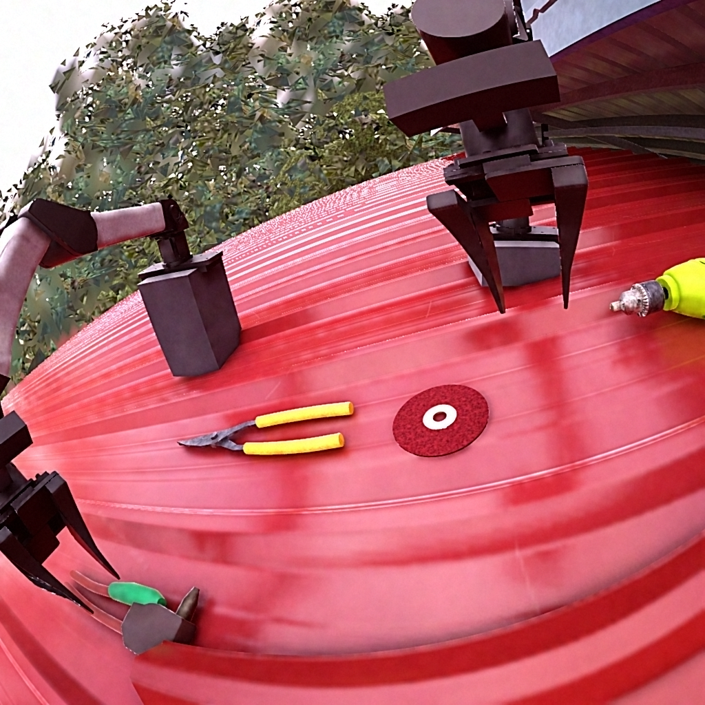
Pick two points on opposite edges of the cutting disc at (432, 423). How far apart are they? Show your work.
True size ≈ 10.3 cm
Edge pixels: (393, 436), (488, 405)
Size in pixels = √((488 − 393)² + (436 − 405)²) = 100 px
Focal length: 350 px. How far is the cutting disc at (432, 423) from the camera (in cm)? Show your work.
Distance from the camera = focal length × true size ÷ size in pixels = 350 × 10.3 ÷ 100 = 36.1 cm
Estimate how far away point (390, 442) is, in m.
0.350
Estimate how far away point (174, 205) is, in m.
0.573
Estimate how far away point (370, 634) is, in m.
0.188
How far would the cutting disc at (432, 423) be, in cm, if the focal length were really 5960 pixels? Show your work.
Distance from the camera = focal length × true size ÷ size in pixels = 5960 × 10.3 ÷ 100 = 613.9 cm
